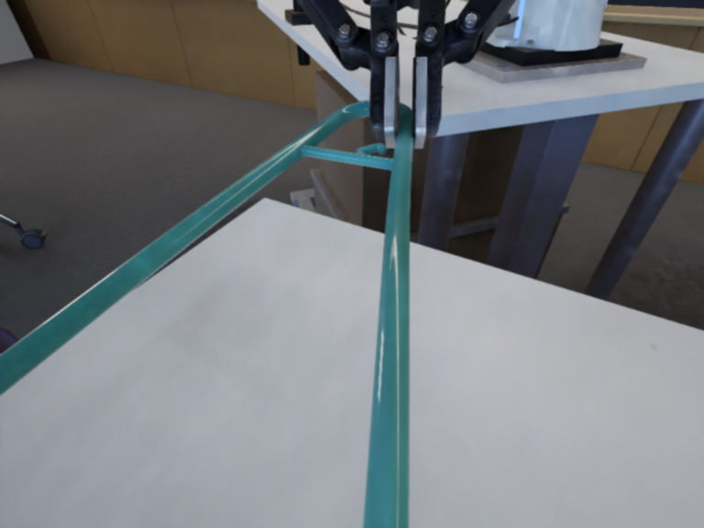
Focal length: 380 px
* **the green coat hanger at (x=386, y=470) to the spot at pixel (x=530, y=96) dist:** 0.525 meters
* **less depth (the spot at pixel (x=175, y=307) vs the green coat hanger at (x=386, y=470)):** the green coat hanger at (x=386, y=470)
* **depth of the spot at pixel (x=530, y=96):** 0.481 meters
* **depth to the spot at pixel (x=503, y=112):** 0.456 meters
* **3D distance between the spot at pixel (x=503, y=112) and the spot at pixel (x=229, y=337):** 0.414 meters
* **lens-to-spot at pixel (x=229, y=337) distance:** 0.204 meters
